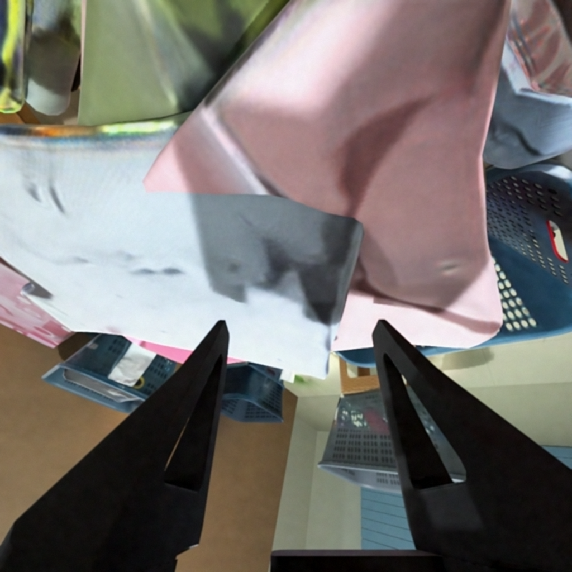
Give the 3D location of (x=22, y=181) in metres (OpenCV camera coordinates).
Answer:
(-0.135, -0.054, 0.118)

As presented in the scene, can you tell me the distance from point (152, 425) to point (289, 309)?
71 mm

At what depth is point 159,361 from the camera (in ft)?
3.380

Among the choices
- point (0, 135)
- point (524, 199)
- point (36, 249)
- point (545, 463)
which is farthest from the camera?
point (524, 199)

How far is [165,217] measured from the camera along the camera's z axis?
4.15 inches

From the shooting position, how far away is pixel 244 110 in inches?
2.54

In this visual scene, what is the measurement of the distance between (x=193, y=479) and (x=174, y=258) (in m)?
0.095

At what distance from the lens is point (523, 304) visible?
1.760 ft

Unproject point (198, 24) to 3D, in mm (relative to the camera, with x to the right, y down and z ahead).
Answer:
(-26, -76, 67)

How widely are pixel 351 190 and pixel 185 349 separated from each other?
229mm

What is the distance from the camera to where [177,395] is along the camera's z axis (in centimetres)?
6.8

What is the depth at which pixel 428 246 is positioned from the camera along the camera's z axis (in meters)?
0.090

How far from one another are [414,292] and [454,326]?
1.29 inches

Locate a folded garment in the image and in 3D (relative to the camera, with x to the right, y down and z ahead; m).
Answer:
(184, 253), at (-0.050, -0.016, 0.114)

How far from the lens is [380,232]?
0.292 feet

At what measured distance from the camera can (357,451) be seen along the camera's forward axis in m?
0.912

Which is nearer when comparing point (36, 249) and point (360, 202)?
point (360, 202)

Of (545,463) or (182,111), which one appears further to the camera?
(182,111)
